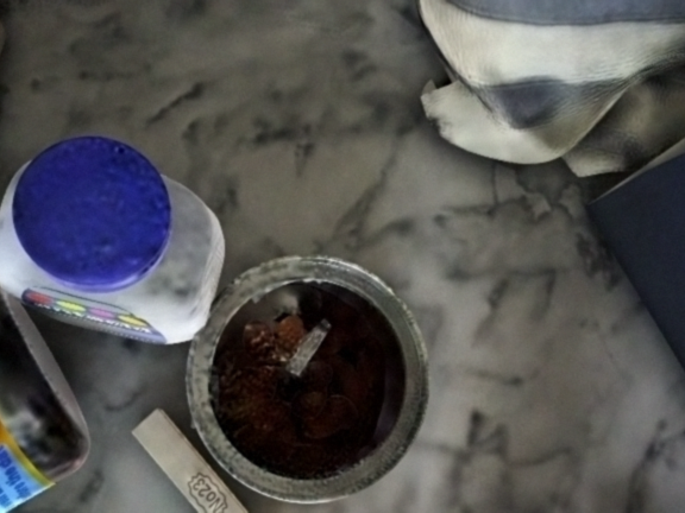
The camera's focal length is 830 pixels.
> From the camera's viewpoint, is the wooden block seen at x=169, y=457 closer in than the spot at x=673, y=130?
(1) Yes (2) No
(1) Yes
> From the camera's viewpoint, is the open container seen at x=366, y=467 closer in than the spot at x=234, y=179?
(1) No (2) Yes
(2) Yes
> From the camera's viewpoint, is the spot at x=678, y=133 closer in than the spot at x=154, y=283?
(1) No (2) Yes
(1) No
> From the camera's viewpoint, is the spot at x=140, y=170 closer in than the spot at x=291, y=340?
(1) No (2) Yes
(2) Yes
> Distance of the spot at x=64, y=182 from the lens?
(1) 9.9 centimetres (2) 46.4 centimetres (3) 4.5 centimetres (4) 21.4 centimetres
(4) 21.4 centimetres
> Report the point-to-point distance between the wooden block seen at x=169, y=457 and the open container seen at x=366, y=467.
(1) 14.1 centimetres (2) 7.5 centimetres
(2) 7.5 centimetres
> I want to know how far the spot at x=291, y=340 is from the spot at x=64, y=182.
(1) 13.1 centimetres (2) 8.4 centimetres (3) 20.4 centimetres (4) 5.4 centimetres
(1) 13.1 centimetres
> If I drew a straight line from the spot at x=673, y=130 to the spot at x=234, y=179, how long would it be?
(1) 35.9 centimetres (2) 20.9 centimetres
(2) 20.9 centimetres
